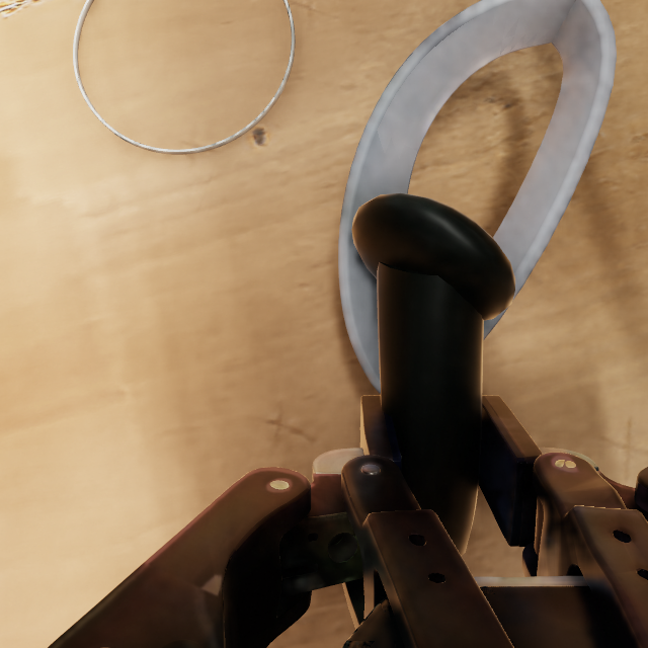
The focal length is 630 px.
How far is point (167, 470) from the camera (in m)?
0.21
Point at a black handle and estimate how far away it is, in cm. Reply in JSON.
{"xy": [391, 246], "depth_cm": 14.1}
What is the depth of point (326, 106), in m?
0.22
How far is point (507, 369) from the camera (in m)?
0.20
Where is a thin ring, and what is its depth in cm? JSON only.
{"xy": [75, 50], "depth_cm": 22.4}
